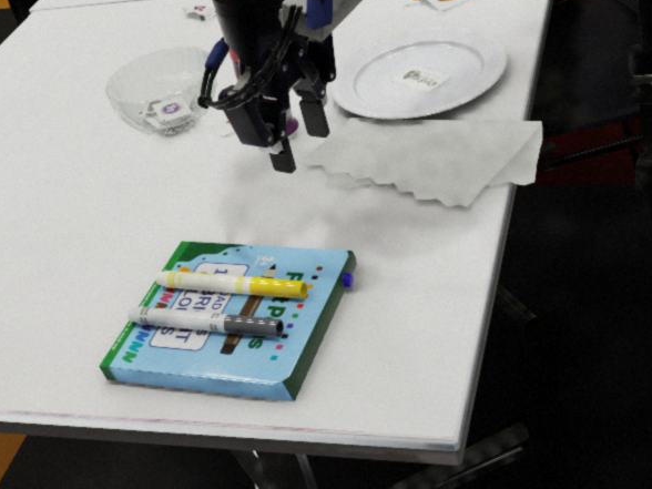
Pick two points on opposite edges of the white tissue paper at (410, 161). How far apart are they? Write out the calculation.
Real size ≈ 22.9 cm
Edge pixels: (302, 160), (536, 163)
Size in pixels = √((536 − 302)² + (163 − 160)²) = 234 px
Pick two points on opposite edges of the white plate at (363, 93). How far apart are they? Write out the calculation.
Real size ≈ 18.9 cm
Edge pixels: (330, 90), (506, 55)
Size in pixels = √((506 − 330)² + (90 − 55)²) = 179 px
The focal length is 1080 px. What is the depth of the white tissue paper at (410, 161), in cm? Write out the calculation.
Distance = focal length × real size / size in pixels = 1080 × 22.9 / 234 = 105.7 cm
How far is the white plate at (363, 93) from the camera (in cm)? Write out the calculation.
Distance = focal length × real size / size in pixels = 1080 × 18.9 / 179 = 114.0 cm
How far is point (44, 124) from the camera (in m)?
1.276
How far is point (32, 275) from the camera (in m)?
1.023
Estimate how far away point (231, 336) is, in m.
0.854
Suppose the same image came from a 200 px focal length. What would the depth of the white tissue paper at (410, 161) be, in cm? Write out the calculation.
Distance = focal length × real size / size in pixels = 200 × 22.9 / 234 = 19.6 cm
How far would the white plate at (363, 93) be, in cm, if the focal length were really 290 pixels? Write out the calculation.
Distance = focal length × real size / size in pixels = 290 × 18.9 / 179 = 30.6 cm
